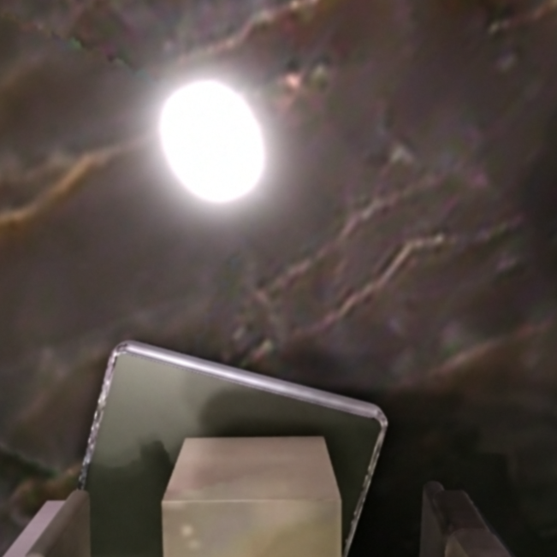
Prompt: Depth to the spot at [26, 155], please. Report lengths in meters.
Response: 0.220 m

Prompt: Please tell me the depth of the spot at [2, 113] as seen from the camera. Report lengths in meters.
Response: 0.218 m

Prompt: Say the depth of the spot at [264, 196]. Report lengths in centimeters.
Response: 22.3 cm

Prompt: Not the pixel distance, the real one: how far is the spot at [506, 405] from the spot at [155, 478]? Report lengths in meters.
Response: 0.137 m

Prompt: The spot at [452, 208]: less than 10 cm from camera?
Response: No

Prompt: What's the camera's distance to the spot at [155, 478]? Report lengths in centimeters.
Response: 21.4 cm

